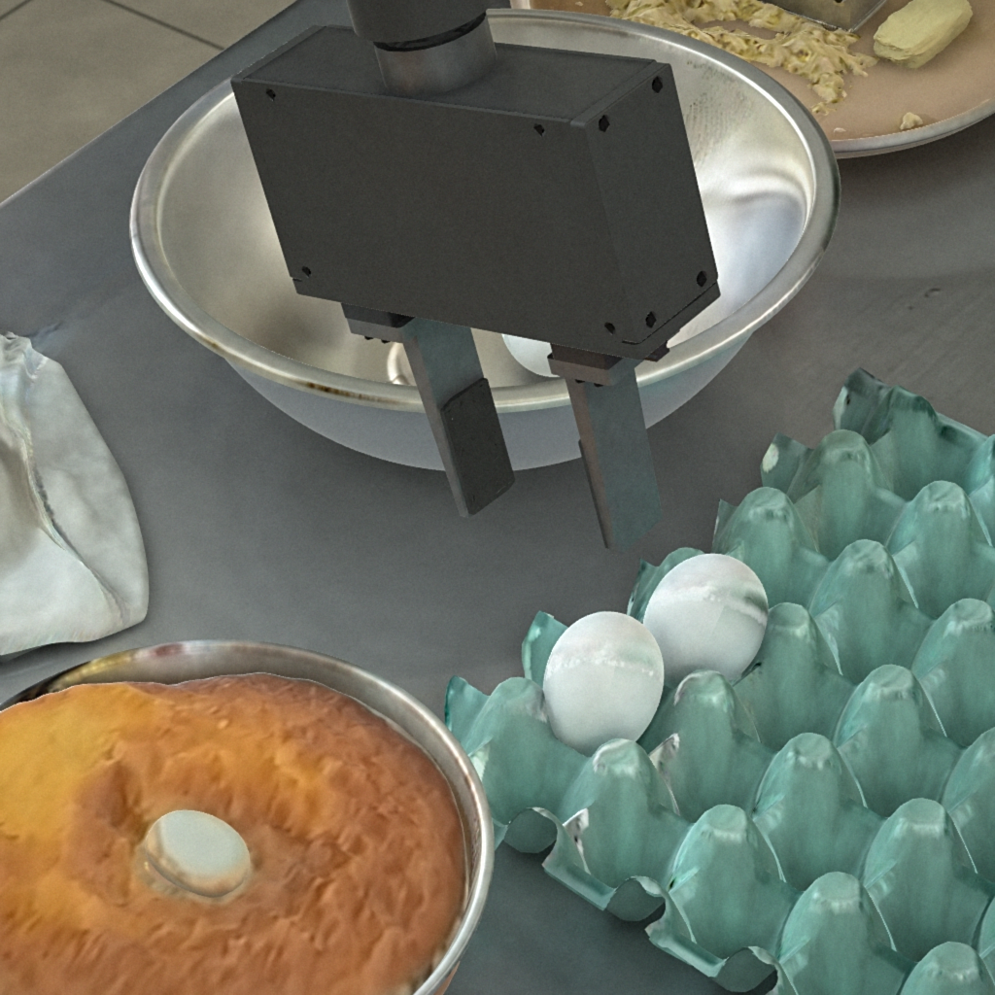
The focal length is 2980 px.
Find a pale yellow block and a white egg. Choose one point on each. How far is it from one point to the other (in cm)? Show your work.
Pale yellow block: at (925, 28), depth ~ 143.9 cm
White egg: at (582, 702), depth ~ 105.9 cm
Gap across the image ~ 34.7 cm
Depth gap = 143.9 - 105.9 = 38.0 cm
Total distance = sqrt(gap across the image**2 + depth gap**2) = sqrt(34.7**2 + 38.0**2) = 51.5 cm
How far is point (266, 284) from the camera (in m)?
1.29
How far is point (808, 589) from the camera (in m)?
1.15
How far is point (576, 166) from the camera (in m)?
0.90
